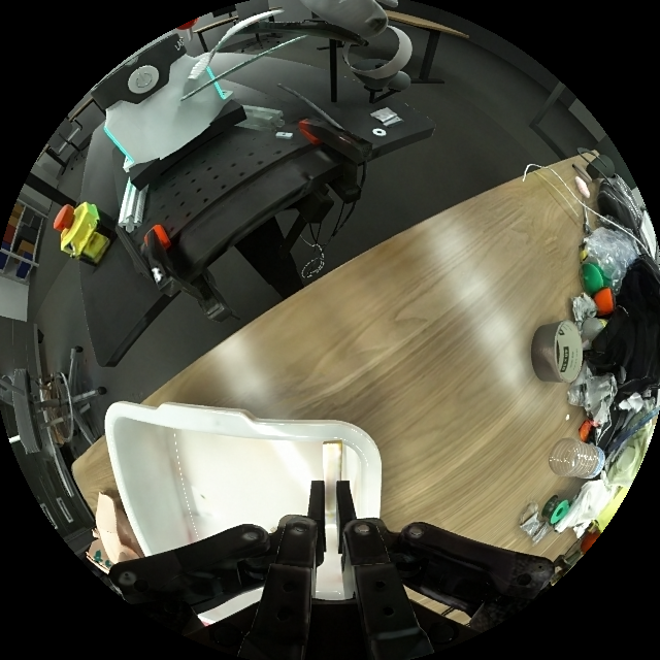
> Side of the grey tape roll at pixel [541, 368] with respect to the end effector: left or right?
right
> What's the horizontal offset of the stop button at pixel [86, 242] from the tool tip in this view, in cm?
left: 34.5 cm
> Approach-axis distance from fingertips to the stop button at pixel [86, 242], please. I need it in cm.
5.4 cm
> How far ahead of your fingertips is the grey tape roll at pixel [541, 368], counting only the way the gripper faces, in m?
0.108 m
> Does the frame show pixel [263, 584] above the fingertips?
no
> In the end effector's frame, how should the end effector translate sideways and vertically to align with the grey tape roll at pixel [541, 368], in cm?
right: 28.0 cm and up: 4.9 cm
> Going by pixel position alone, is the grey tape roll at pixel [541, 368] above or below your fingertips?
above
